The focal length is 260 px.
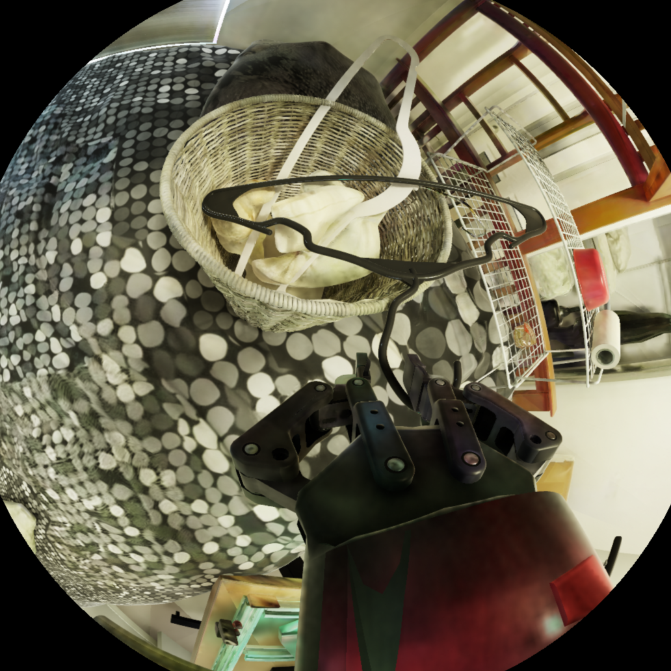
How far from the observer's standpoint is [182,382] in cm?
32.6

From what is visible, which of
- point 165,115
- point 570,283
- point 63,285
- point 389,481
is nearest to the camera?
point 389,481

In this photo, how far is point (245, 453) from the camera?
0.244 ft

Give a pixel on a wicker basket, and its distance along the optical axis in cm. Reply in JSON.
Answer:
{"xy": [332, 302], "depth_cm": 17.1}

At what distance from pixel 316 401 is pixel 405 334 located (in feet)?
1.548

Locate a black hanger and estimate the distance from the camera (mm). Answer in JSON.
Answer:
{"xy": [410, 275], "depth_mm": 189}

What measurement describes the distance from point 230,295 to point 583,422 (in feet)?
6.409

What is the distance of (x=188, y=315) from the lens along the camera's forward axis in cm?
34.6

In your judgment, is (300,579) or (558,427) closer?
(300,579)

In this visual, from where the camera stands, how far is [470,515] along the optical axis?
0.031 meters

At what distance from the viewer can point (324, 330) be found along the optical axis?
455 millimetres

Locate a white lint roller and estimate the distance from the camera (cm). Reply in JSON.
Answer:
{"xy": [605, 358], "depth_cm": 27.6}

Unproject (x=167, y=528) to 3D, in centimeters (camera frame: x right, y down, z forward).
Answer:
(-27.1, 30.7, 26.5)

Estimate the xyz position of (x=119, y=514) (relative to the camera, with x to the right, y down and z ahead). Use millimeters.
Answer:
(-337, 275, 226)

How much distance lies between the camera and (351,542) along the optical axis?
1.47 inches

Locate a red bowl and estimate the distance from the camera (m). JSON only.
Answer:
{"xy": [591, 295], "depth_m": 0.271}

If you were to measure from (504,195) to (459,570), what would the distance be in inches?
71.40

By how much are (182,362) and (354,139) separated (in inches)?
15.25

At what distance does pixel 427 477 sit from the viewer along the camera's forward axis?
6.9 centimetres

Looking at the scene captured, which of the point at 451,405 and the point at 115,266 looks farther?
the point at 115,266

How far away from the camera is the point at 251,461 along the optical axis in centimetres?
7.2
